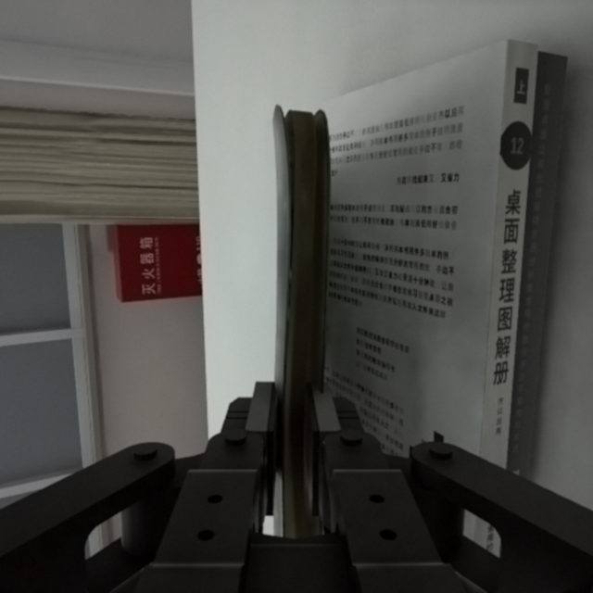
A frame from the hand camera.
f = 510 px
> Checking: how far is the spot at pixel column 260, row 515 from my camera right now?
4.4 inches
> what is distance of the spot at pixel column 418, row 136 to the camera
7.7 inches
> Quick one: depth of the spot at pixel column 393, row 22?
11.1 inches
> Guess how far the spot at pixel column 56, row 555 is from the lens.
3.3 inches
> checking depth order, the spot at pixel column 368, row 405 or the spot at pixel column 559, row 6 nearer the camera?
The spot at pixel column 559, row 6
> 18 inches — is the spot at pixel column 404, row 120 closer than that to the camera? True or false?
True
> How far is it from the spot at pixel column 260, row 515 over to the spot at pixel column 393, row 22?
10.6 inches
